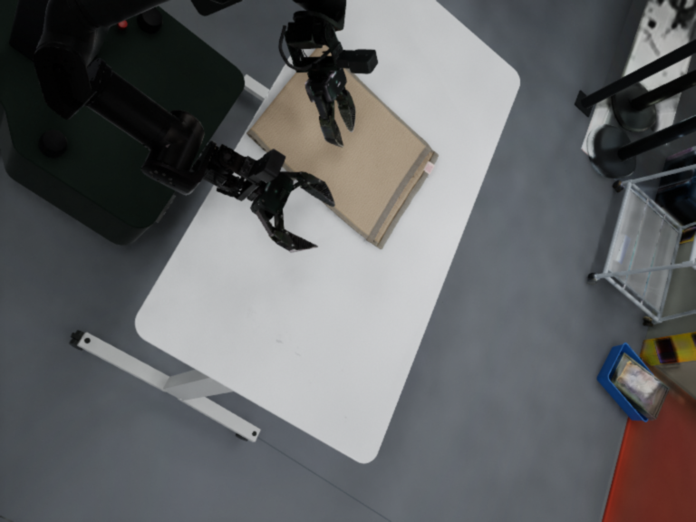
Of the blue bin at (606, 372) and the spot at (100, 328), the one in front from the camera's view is the spot at (100, 328).
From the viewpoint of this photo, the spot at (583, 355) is 3.11 meters away.
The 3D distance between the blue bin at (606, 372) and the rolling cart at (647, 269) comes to 0.46 meters.
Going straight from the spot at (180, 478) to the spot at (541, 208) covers 1.90 meters.
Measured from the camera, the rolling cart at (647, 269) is 3.00 meters away.
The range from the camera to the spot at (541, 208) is 3.18 meters.
